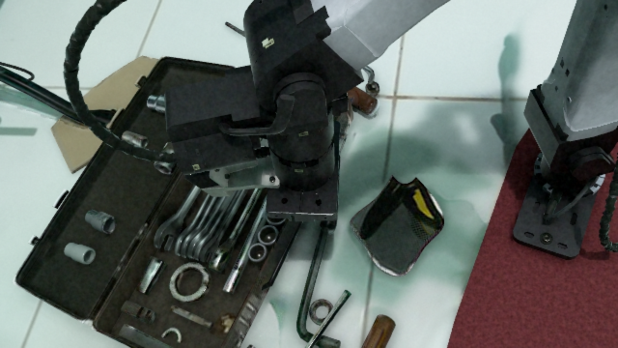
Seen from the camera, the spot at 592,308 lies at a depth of 58 centimetres.
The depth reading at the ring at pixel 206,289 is 67 centimetres.
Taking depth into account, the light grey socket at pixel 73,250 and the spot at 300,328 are 31 centimetres apart.
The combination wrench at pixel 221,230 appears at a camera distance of 70 centimetres.
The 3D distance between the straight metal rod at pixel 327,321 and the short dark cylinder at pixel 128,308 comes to 25 centimetres.
